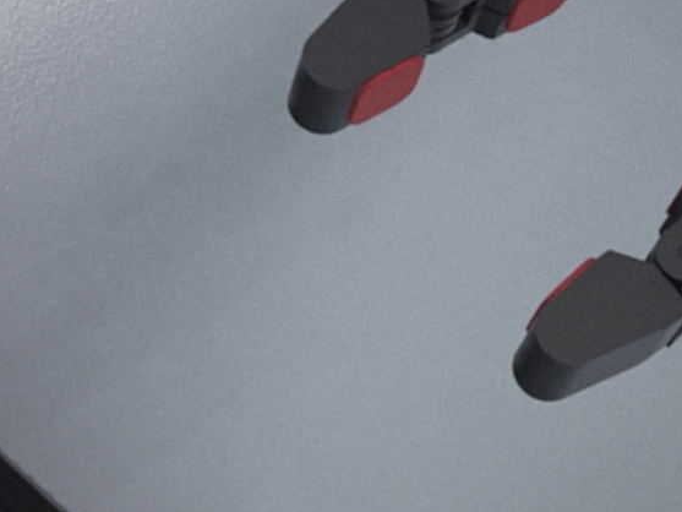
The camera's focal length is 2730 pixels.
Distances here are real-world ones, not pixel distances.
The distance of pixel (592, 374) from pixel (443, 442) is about 1.0 m.
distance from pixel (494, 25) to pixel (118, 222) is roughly 1.0 m
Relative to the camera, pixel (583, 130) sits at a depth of 2.0 m.
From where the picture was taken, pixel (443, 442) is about 1.9 m away.
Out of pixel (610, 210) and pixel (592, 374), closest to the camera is pixel (592, 374).
